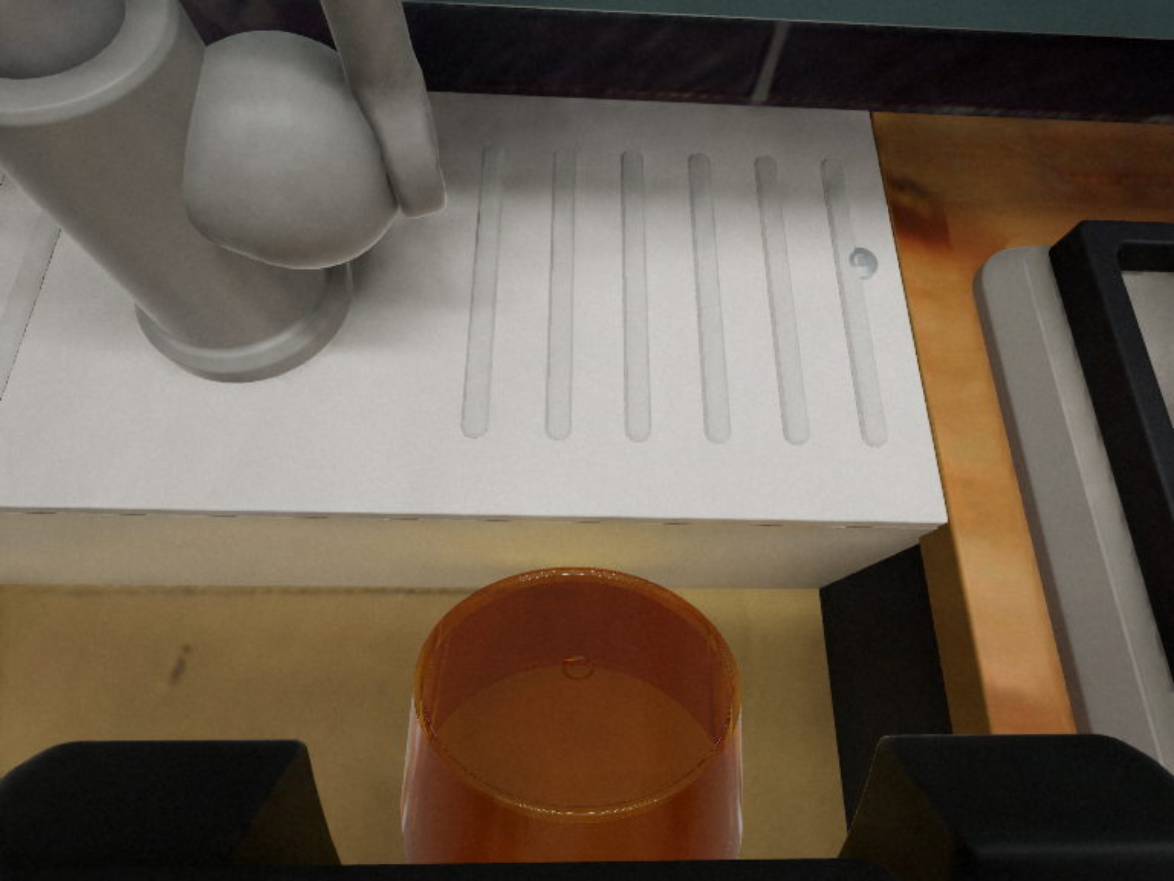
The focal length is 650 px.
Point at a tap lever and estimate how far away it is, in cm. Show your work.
Pixel: (381, 40)
Edges: (362, 112), (426, 91)
Size in the image = √((426 − 362)² + (112 − 91)²) = 67 px
Physical size ≈ 1.1 cm
Distance = focal length × physical size / size in the image = 650 × 1.1 / 67 = 10.7 cm
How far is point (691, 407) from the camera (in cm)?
15.8
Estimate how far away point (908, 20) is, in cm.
13.4
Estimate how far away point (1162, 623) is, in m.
0.130
